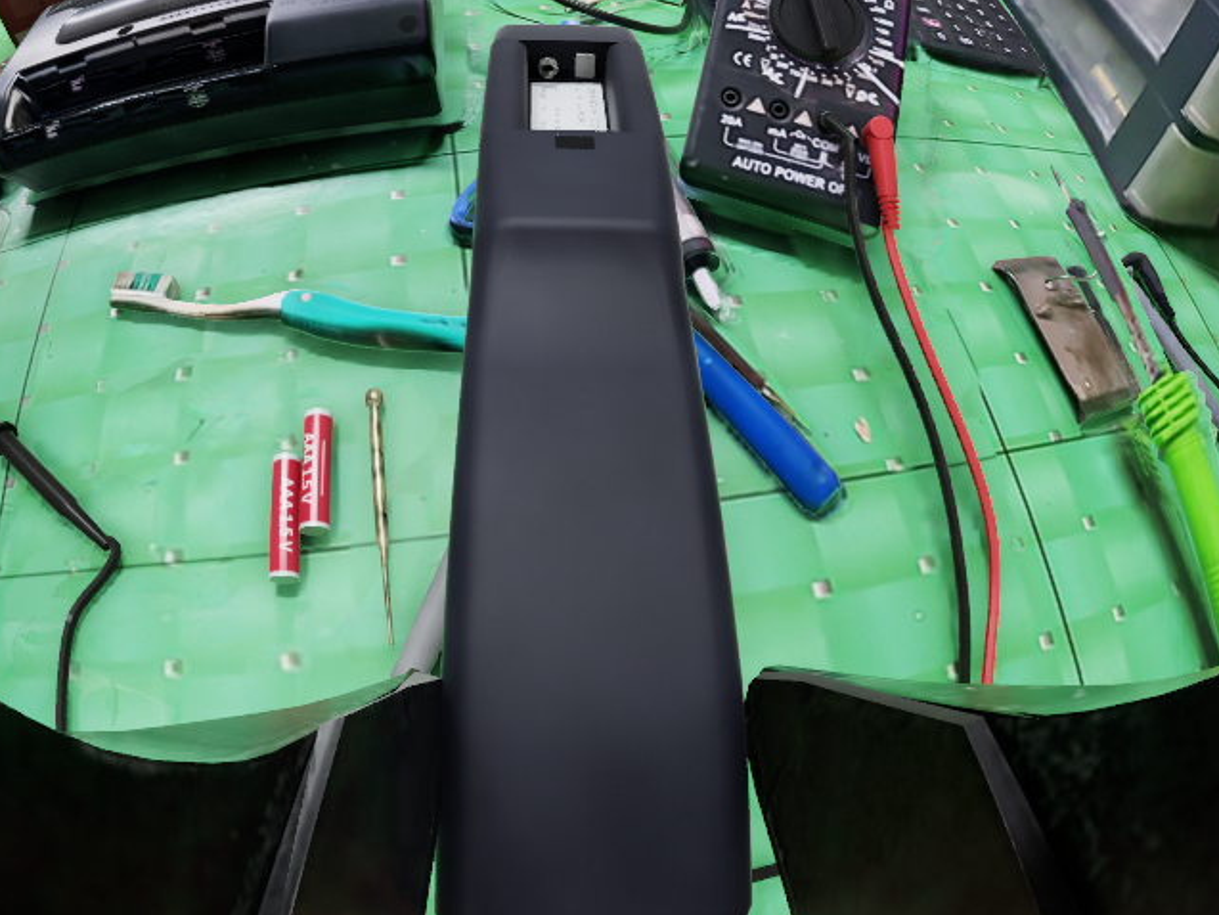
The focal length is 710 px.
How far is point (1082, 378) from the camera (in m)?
0.24
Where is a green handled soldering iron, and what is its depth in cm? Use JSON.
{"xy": [1174, 416], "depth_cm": 18.9}
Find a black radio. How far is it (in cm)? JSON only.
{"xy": [326, 14], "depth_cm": 25.2}
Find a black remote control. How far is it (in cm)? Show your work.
Location: (596, 462)
Endpoints: (452, 487), (717, 487)
Apparent span = 717 - 452 = 265 px
Physical span: about 4.5 cm
Depth = focal length * physical span / apparent span = 710 * 4.5 / 265 = 12.1 cm
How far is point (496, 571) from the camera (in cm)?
10.8
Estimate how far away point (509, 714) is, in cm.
9.6
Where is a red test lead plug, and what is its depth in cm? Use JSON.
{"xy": [881, 156], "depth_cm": 23.2}
